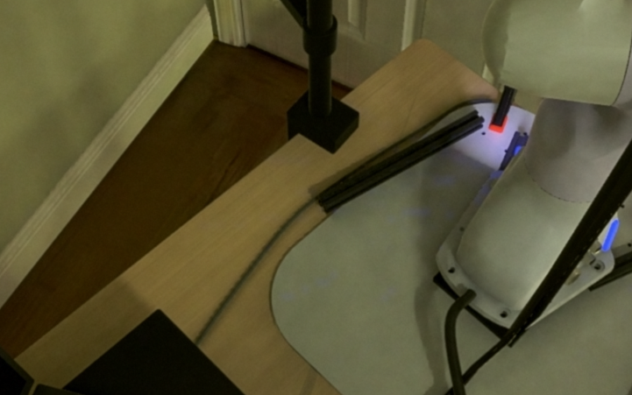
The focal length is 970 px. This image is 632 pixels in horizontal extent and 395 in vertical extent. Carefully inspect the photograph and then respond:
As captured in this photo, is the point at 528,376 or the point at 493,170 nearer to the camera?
the point at 528,376

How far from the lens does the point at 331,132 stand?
1.26 meters

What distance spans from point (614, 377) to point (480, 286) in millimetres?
184

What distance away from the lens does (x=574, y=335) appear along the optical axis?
1.14 meters

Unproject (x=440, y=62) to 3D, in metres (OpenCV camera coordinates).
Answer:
(0.176, -0.191, 1.359)

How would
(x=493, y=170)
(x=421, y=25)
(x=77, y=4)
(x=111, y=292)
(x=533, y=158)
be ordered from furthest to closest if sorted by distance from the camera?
(x=421, y=25)
(x=77, y=4)
(x=493, y=170)
(x=111, y=292)
(x=533, y=158)

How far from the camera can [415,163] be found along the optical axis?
1.26m

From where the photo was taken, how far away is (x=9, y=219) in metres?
2.09

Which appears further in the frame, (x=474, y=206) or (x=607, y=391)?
(x=474, y=206)

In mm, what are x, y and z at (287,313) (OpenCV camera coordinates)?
(-34, 137, 1154)

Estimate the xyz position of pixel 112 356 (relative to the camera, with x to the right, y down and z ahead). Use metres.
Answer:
(-0.214, 0.167, 1.040)

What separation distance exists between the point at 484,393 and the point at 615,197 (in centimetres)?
32.8

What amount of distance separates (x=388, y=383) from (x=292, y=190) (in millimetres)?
286

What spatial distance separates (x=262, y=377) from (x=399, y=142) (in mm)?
365

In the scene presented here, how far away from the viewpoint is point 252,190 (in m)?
1.25

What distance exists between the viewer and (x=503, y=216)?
1.08 metres

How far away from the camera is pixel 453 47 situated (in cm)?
215.0

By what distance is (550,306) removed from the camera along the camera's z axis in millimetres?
1113

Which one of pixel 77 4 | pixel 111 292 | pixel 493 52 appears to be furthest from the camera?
pixel 77 4

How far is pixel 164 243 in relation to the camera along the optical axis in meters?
1.21

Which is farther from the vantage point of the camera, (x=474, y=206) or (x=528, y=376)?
(x=474, y=206)

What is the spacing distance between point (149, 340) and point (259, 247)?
8.35 inches

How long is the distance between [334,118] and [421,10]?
923mm
